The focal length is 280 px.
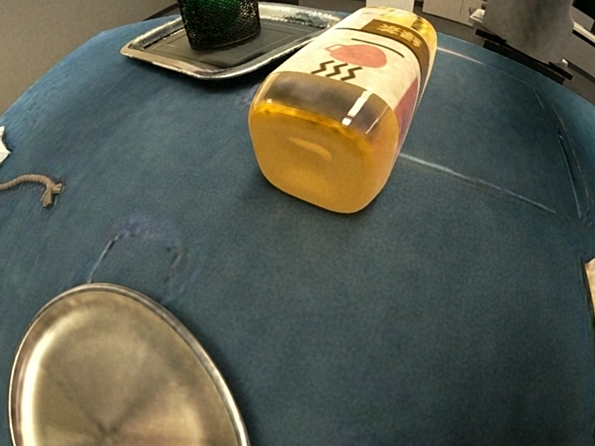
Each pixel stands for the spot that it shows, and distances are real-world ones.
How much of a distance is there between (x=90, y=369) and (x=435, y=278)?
0.160 metres

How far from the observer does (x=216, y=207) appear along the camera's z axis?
0.134 meters

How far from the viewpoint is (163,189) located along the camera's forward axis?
0.144 meters

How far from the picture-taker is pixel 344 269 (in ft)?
0.371

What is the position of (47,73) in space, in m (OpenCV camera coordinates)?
(-0.533, -0.320, 0.365)

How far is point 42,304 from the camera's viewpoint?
10.9cm

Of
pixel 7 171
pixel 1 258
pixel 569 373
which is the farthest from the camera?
pixel 7 171

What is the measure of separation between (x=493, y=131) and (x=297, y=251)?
163mm

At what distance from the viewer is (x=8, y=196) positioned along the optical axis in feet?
0.536

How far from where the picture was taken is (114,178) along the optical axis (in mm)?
153

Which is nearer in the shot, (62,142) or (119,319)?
(119,319)

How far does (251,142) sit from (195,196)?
0.150 feet

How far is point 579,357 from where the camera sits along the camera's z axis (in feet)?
0.247

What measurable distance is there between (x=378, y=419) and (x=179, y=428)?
0.245 feet

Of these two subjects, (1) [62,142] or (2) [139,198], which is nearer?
(2) [139,198]

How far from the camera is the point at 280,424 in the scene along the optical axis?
0.269ft

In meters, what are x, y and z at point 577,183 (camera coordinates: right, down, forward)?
(0.205, -0.031, 0.130)
